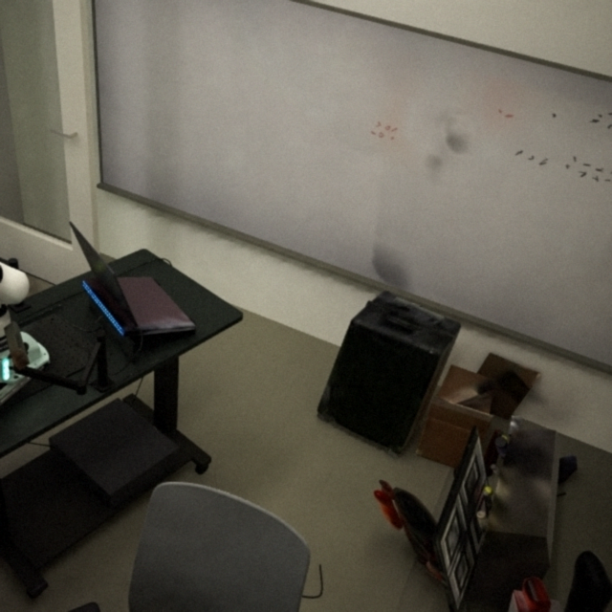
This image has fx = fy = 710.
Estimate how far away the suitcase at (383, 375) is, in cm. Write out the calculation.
Real size ≈ 68.3 cm
Endpoints: (358, 435), (414, 304)
Apparent size = √((414 - 358)² + (435 - 304)²) = 142 px
Depth = focal length × real size / apparent size = 710 × 68.3 / 142 = 341.5 cm
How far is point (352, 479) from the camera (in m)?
3.238
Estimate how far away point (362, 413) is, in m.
3.327
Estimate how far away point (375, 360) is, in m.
3.175
